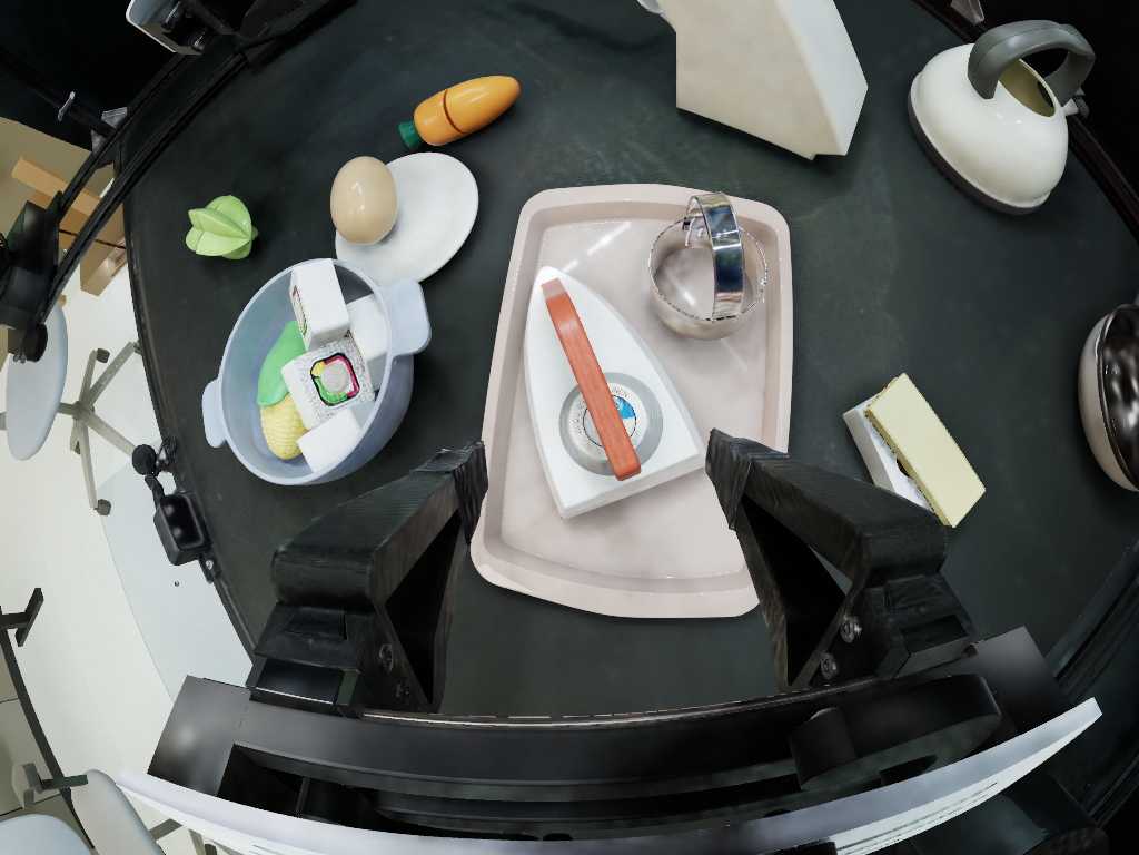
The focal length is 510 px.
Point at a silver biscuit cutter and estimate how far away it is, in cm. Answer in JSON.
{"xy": [732, 255], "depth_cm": 18.3}
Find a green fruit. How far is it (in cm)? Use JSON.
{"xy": [225, 213], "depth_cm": 28.8}
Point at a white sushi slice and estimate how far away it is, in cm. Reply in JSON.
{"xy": [319, 308], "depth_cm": 22.1}
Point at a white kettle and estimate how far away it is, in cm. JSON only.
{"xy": [986, 98], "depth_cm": 17.9}
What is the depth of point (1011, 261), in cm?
22.5
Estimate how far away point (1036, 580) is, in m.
0.201
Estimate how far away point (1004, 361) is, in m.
0.220
